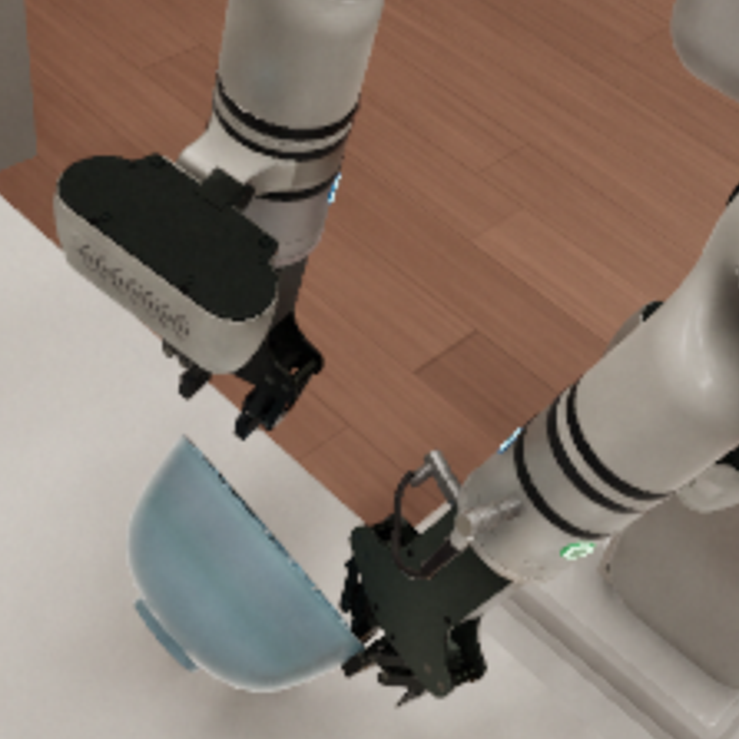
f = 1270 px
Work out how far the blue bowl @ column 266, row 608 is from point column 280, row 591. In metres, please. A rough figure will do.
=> 0.01
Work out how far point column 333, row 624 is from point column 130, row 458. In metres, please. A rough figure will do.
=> 0.30
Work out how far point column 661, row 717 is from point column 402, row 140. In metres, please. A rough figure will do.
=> 1.37
